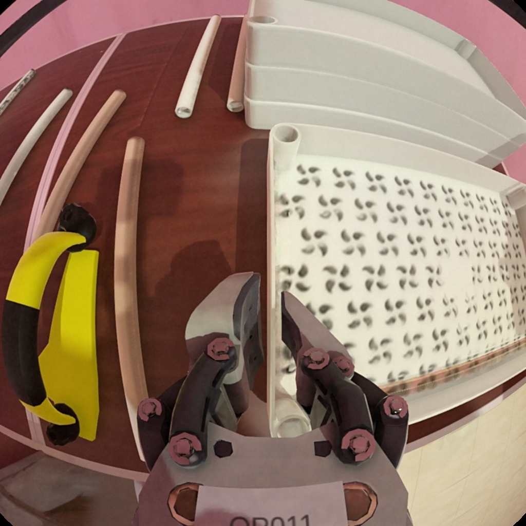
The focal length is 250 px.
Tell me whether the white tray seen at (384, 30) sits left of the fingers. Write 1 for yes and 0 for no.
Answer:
0
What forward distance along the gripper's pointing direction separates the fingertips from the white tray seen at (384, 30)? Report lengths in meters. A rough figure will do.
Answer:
Close to 0.19 m.
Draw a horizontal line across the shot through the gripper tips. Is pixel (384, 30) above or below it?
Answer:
In the shot, pixel (384, 30) is above the gripper tips.
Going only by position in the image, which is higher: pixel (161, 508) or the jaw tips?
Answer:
In the image, the jaw tips appear higher than pixel (161, 508).
